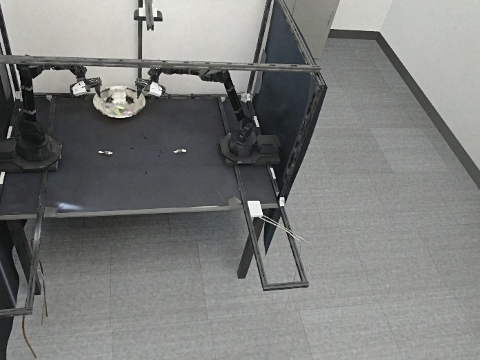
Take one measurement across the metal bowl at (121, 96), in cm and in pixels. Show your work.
Physical size ≈ 25.1 cm
Edge pixels: (93, 103), (145, 103)
Size in the image = 145 - 93 = 52 px
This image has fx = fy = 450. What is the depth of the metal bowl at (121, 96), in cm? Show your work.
Depth = focal length × physical size / size in the image = 450 × 25.1 / 52 = 217.2 cm
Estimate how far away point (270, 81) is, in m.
2.258
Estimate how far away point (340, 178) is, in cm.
328.2
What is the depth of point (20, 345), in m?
2.160
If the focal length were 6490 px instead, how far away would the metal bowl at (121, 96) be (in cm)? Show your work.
Depth = focal length × physical size / size in the image = 6490 × 25.1 / 52 = 3132.7 cm
